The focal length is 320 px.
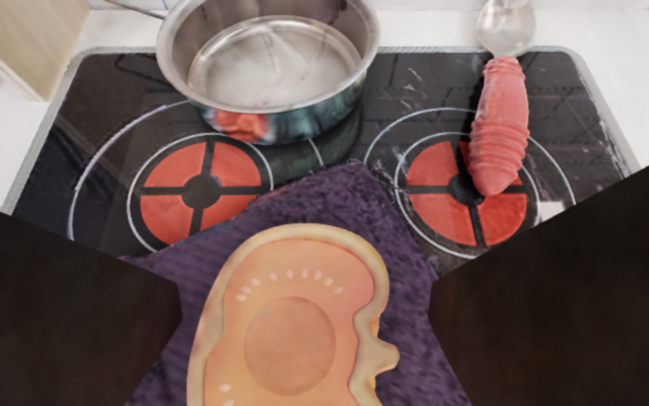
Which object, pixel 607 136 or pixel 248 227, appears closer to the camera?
pixel 248 227

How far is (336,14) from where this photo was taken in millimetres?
168

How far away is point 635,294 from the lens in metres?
0.032

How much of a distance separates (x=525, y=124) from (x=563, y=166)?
0.028 metres

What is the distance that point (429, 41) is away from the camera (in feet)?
0.611

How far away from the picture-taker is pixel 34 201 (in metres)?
0.135

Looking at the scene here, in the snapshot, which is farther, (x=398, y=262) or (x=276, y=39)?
(x=276, y=39)

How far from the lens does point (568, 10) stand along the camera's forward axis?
0.653ft

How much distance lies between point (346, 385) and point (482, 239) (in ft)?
0.279

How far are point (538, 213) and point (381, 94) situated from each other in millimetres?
89

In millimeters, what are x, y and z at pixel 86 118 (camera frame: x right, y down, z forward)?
(-115, -41, 154)

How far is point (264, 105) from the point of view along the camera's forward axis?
0.157 metres

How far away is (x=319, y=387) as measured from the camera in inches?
2.87

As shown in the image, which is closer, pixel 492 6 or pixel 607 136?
pixel 607 136

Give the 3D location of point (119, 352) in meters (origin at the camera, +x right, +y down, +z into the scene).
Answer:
(-0.040, 0.029, 0.062)

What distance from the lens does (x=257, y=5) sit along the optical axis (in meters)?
0.174

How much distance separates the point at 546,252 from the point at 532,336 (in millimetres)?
13

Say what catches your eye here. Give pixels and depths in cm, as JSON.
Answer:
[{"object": "spoon", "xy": [502, 106], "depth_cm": 14.0}]
